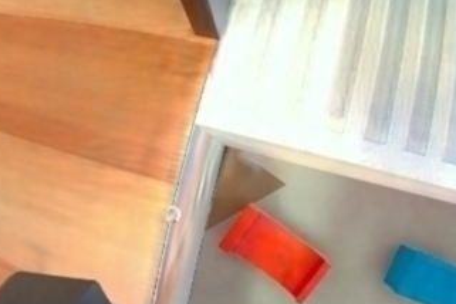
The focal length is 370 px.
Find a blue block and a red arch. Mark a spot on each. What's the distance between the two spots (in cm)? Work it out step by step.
Blue block: pixel (438, 281), depth ≈ 20.5 cm
Red arch: pixel (246, 232), depth ≈ 21.5 cm
Offset across the image ≈ 12.1 cm
Depth offset = 21.5 - 20.5 = 1.0 cm
Total distance = √(offset across the image² + depth offset²) = √(12.1² + 1.0²) = 12.1 cm
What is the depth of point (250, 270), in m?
0.234
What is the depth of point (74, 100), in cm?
14.9
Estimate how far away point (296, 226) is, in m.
0.236
